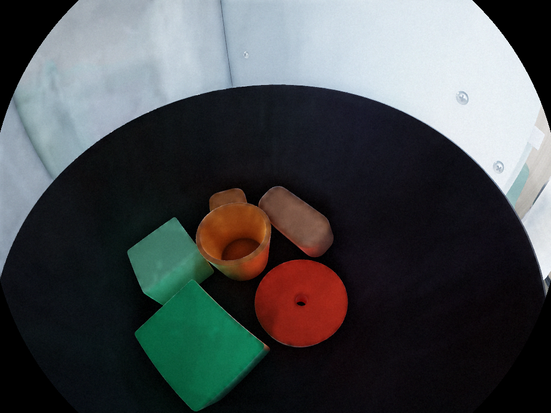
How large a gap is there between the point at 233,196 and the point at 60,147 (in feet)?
0.649

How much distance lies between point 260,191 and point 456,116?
4.89 inches

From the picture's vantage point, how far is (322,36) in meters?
0.098

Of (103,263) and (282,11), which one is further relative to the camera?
(282,11)

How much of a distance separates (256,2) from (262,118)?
135 millimetres

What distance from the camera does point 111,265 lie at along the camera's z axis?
0.241 feet

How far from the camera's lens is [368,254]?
0.256 ft

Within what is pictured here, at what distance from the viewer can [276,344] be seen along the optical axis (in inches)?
2.49

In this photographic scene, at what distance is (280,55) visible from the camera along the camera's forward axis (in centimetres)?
13.4

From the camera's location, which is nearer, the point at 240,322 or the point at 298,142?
the point at 240,322

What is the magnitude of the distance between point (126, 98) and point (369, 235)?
23.0 centimetres

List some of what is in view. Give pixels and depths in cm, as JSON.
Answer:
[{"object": "orange toy cup", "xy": [219, 234], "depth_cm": 8.9}, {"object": "green block", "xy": [204, 360], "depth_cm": 4.1}, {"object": "brown rounded block", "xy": [318, 241], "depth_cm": 7.2}, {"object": "red disc", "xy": [291, 332], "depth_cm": 5.7}]

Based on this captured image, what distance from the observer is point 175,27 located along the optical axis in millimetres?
121

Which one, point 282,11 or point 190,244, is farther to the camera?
point 282,11

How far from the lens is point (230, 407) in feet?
0.144

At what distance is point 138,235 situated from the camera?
3.57 inches

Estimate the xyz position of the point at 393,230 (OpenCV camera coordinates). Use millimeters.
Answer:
(48, 10, 70)

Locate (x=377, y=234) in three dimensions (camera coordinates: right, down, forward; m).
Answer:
(0.044, 0.012, 0.077)
